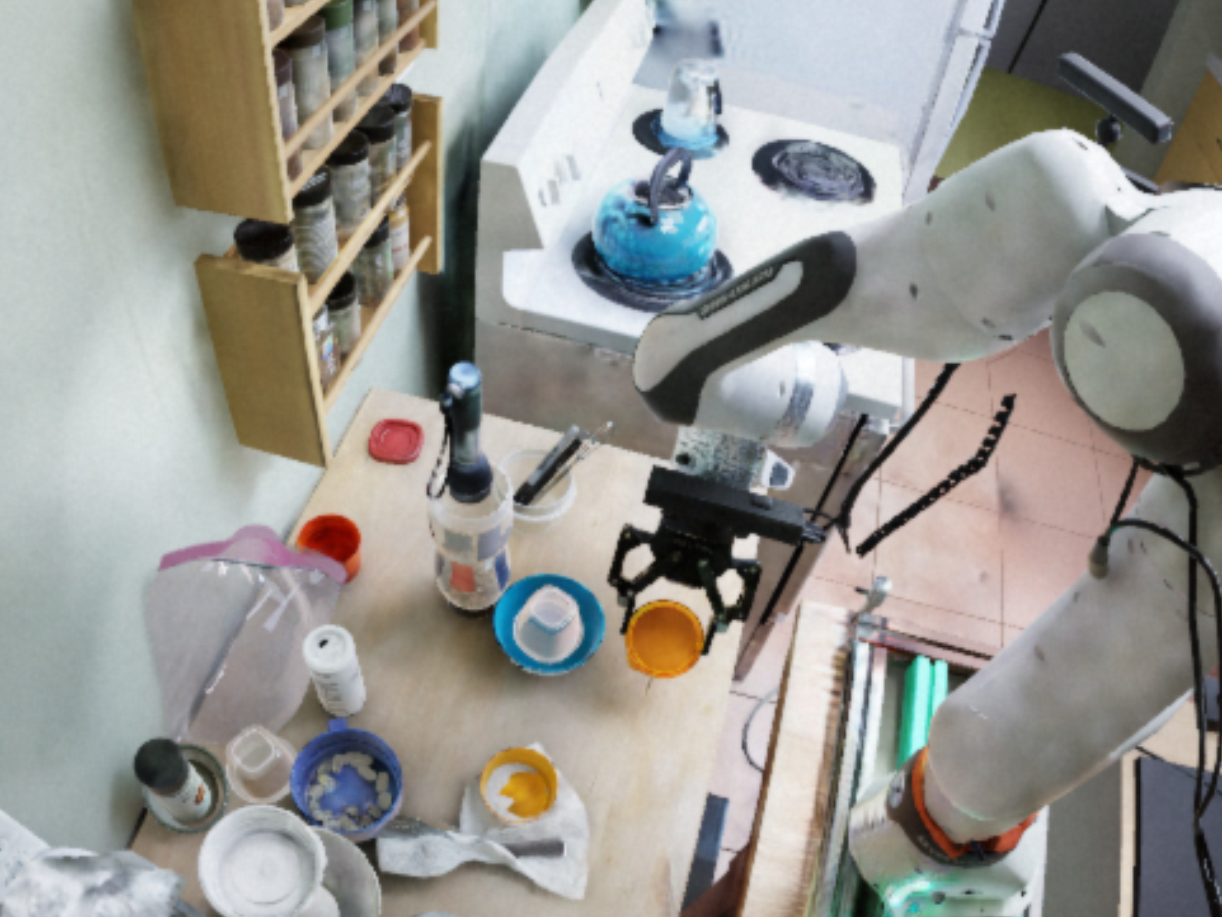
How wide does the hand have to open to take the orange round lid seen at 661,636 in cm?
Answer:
Somewhere near 7.7 cm.
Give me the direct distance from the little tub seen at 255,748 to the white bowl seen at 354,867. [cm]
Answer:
It's about 14.6 cm.
